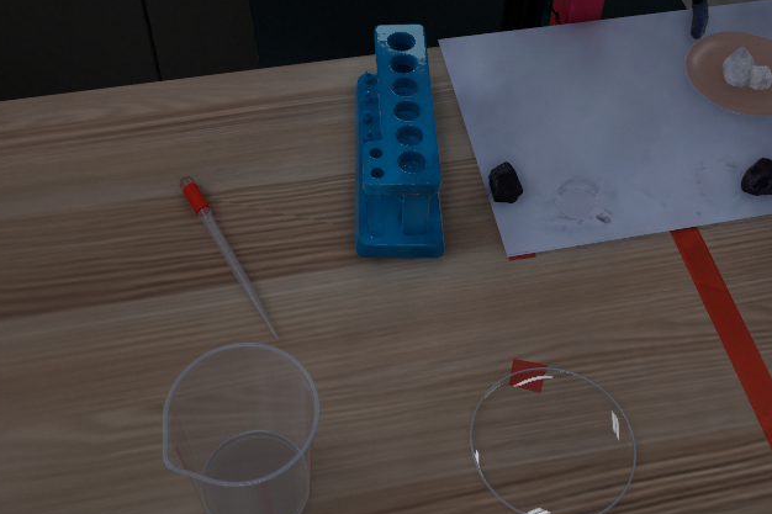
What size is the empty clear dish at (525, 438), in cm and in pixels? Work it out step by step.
Physical size ≈ 9.5 cm
Opposite edges: (492, 385), (613, 506)
Size in the image = √((613 - 492)² + (506 - 385)²) = 171 px
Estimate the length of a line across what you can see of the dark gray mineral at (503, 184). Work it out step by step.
Physical size ≈ 2.8 cm
Opposite edges: (496, 166), (511, 203)
Size in the image = √((511 - 496)² + (203 - 166)²) = 40 px
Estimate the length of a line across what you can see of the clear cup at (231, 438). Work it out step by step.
Physical size ≈ 7.3 cm
Opposite edges: (162, 430), (311, 449)
Size in the image = √((311 - 162)² + (449 - 430)²) = 150 px
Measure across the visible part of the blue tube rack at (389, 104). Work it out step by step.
Physical size ≈ 16.7 cm
Opposite edges: (400, 24), (400, 257)
Size in the image = 257 - 24 = 233 px
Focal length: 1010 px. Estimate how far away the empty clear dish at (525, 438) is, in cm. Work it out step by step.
Depth = focal length · physical size / size in the image = 1010 · 9.5 / 171 = 56.1 cm
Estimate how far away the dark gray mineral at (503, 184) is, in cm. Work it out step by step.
Depth = focal length · physical size / size in the image = 1010 · 2.8 / 40 = 70.7 cm
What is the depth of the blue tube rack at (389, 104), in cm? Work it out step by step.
Depth = focal length · physical size / size in the image = 1010 · 16.7 / 233 = 72.4 cm
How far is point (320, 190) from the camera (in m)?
0.713
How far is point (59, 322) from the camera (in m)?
0.640
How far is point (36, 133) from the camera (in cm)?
74.5
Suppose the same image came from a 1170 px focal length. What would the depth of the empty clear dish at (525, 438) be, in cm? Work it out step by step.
Depth = focal length · physical size / size in the image = 1170 · 9.5 / 171 = 65.0 cm
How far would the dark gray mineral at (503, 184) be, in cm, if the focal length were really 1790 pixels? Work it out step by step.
Depth = focal length · physical size / size in the image = 1790 · 2.8 / 40 = 125.3 cm
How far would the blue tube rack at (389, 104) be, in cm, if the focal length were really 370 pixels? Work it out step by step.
Depth = focal length · physical size / size in the image = 370 · 16.7 / 233 = 26.5 cm
